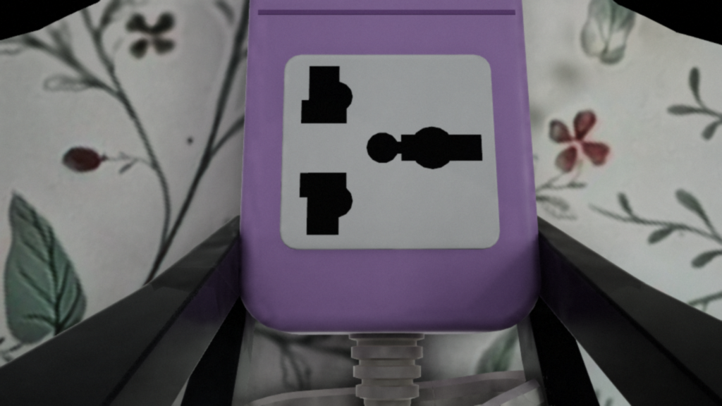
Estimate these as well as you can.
Under 9 inches from the camera, the spot at x=573, y=374? Reply YES or NO.
YES
How far is the purple power strip near x=361, y=187 from me, looking through this camera? Answer in a sentence.
It's 3.9 inches away.
What's the camera's distance to the spot at x=482, y=292? Tell me briefly.
Depth: 3.7 inches.
What depth would a depth sensor at the camera report for the spot at x=214, y=364? Answer in a sentence.
I'd say 3.8 inches.
Tell me how far it is between the spot at x=573, y=374 and the purple power strip near x=361, y=187. Tell me briefly.
Around 1.7 inches.
